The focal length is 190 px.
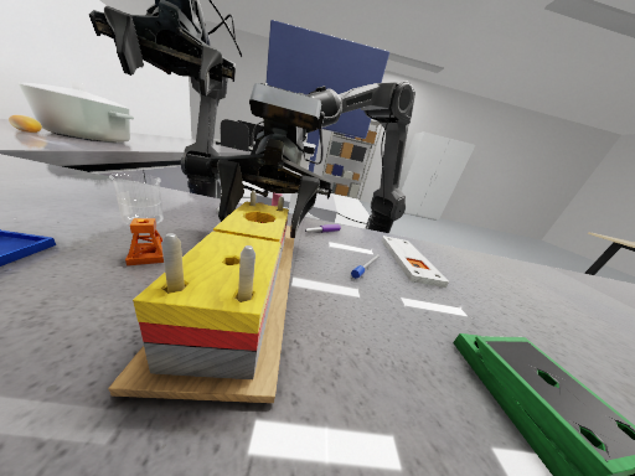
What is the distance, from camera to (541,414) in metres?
0.119

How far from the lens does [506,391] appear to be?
0.137m

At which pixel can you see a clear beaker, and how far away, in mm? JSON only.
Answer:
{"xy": [134, 187], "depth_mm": 232}

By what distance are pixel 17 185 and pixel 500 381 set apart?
630 mm

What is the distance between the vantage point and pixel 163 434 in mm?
93

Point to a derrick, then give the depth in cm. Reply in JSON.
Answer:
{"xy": [148, 257], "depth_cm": 19.2}

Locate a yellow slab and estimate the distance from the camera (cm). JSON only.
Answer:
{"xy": [213, 298], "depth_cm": 9.5}

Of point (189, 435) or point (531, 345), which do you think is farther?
point (531, 345)

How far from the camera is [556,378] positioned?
0.138m

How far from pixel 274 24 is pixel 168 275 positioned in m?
1.105

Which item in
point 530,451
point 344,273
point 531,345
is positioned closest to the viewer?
point 530,451

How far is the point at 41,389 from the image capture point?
9.8cm

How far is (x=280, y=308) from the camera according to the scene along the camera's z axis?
168 mm

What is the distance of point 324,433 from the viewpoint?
10.6 cm

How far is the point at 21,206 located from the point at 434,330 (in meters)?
0.511

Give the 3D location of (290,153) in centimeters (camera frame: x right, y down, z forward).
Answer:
(-3.5, -11.1, 25.0)

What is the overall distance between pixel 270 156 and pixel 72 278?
21.3 centimetres

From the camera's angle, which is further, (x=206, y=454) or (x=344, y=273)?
(x=344, y=273)

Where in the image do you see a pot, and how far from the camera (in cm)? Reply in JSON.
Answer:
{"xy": [66, 119], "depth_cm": 64.6}

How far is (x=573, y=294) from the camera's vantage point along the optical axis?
359 mm

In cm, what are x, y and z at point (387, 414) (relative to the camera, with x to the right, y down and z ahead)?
(4.4, 11.1, 12.0)

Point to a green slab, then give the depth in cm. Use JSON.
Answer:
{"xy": [600, 454], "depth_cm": 10.0}

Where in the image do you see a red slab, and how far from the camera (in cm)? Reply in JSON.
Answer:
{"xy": [159, 329], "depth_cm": 9.3}
